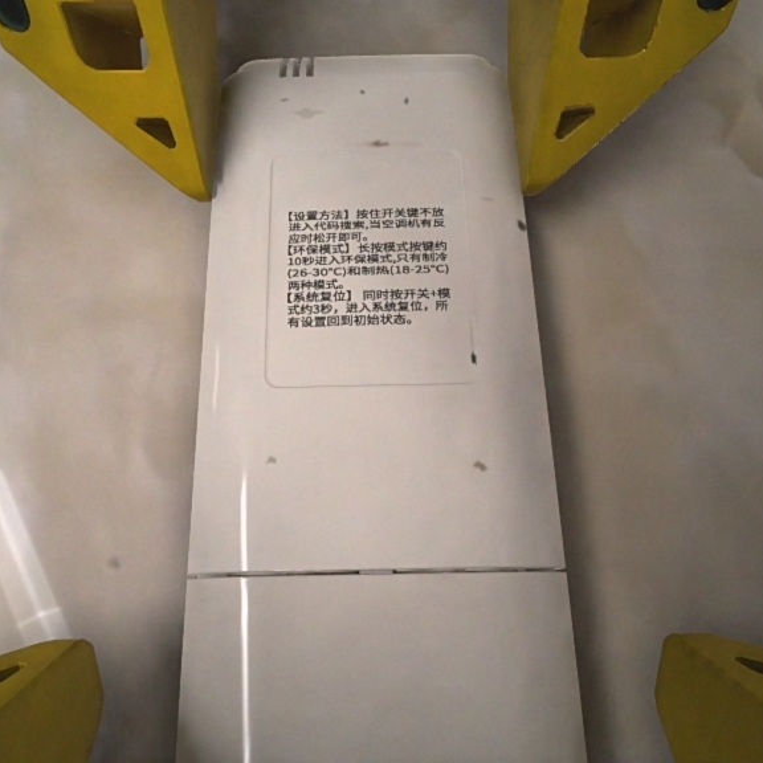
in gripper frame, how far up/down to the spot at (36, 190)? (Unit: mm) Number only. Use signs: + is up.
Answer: +59
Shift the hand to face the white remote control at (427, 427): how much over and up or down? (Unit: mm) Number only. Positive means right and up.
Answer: +7, +31
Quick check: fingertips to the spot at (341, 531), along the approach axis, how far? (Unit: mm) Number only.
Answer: 5
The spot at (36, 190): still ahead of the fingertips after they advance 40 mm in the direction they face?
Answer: Yes
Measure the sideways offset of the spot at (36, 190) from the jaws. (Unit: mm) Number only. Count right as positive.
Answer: -68
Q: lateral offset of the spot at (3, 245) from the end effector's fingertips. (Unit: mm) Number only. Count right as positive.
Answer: -73
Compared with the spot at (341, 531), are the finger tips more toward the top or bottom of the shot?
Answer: Bottom
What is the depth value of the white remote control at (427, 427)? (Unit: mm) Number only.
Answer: 92
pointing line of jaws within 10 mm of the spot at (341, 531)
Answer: No
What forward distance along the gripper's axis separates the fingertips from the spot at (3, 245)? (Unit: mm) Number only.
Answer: 57
